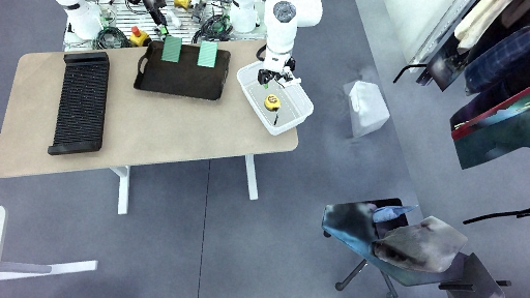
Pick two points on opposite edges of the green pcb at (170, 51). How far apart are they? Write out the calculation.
Real span ≈ 11.5 cm
Edges: (169, 60), (174, 37)
Apparent span = √((174 − 169)² + (60 − 37)²) = 24 px
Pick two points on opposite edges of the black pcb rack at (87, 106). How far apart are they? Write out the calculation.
Real span ≈ 18.9 cm
Edges: (60, 102), (105, 106)
Apparent span = √((105 − 60)² + (106 − 102)²) = 45 px
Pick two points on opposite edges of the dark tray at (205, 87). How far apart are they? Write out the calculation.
Real span ≈ 40.0 cm
Edges: (137, 64), (226, 76)
Apparent span = √((226 − 137)² + (76 − 64)²) = 90 px
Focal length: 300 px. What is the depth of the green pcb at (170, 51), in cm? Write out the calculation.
Depth = focal length × real span ÷ apparent span = 300 × 11.5 ÷ 24 = 143.8 cm
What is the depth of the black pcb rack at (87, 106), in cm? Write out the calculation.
Depth = focal length × real span ÷ apparent span = 300 × 18.9 ÷ 45 = 126.0 cm
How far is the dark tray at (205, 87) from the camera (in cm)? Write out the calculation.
Depth = focal length × real span ÷ apparent span = 300 × 40.0 ÷ 90 = 133.3 cm
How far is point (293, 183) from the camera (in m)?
2.15
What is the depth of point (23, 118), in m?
1.28
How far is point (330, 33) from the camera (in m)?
2.73
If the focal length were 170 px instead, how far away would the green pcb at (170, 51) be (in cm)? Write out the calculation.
Depth = focal length × real span ÷ apparent span = 170 × 11.5 ÷ 24 = 81.5 cm
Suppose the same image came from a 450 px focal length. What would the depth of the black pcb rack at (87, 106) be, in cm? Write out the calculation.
Depth = focal length × real span ÷ apparent span = 450 × 18.9 ÷ 45 = 189.0 cm
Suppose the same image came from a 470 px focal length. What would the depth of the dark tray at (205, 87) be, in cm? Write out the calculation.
Depth = focal length × real span ÷ apparent span = 470 × 40.0 ÷ 90 = 208.9 cm
